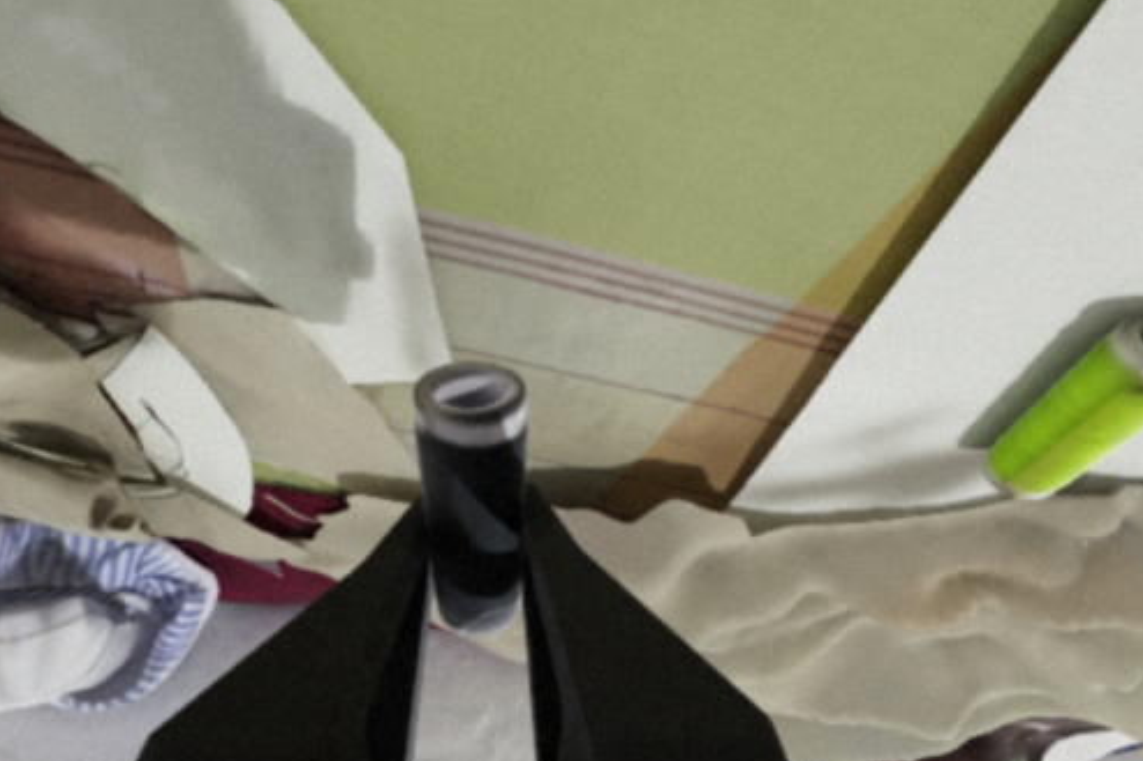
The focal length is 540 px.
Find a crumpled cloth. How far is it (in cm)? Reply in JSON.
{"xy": [3, 655], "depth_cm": 26.5}
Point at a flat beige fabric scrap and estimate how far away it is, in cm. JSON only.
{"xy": [318, 415], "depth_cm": 22.3}
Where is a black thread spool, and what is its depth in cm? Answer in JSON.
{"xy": [491, 410], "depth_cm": 9.2}
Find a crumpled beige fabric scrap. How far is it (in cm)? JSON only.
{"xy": [5, 449], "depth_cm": 23.7}
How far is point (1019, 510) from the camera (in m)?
0.210
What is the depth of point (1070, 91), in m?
0.096
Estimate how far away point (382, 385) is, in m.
0.204
